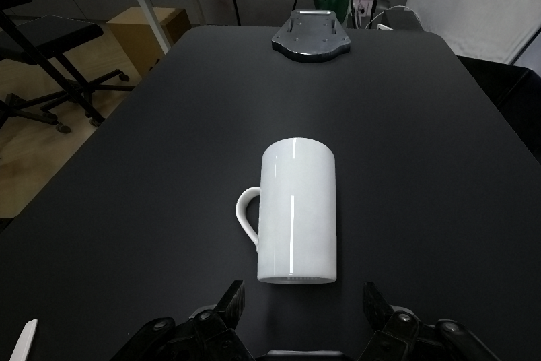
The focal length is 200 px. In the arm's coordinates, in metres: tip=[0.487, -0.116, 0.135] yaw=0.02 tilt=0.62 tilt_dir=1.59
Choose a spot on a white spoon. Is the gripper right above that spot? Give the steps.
White spoon: at (27, 337)
Spot straight below the gripper: (301, 292)
Error right in the image ≈ -0.244 m
Error up in the image ≈ -0.037 m
Image right, in the arm's axes = (cos(yaw), sin(yaw)) = (cos(0.02), sin(0.02)) = (1.000, 0.020)
Image up, in the arm's axes = (-sin(yaw), cos(yaw)) = (-0.020, 1.000)
Move = error right × image right + error up × image up = -0.244 × (1.000, 0.020) + (-0.037) × (-0.020, 1.000) = (-0.243, -0.042) m
New position = tip + move = (0.487, -0.116) + (-0.243, -0.042) = (0.244, -0.158) m
Distance to move = √((-0.243)² + (-0.042)²) = 0.247 m
Lined up (within 0.02 m)? 0.247 ≥ 0.02, so no
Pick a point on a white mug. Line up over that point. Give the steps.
White mug: at (286, 168)
Spot straight below the gripper: (301, 292)
Error right in the image ≈ -0.014 m
Error up in the image ≈ 0.094 m
Image right, in the arm's axes = (cos(yaw), sin(yaw)) = (cos(0.02), sin(0.02)) = (1.000, 0.020)
Image up, in the arm's axes = (-sin(yaw), cos(yaw)) = (-0.020, 1.000)
Move = error right × image right + error up × image up = -0.014 × (1.000, 0.020) + 0.094 × (-0.020, 1.000) = (-0.016, 0.094) m
New position = tip + move = (0.487, -0.116) + (-0.016, 0.094) = (0.471, -0.022) m
Distance to move = √((-0.016)² + 0.094²) = 0.095 m
Lined up before the move (within 0.02 m)? 0.095 ≥ 0.02, so no
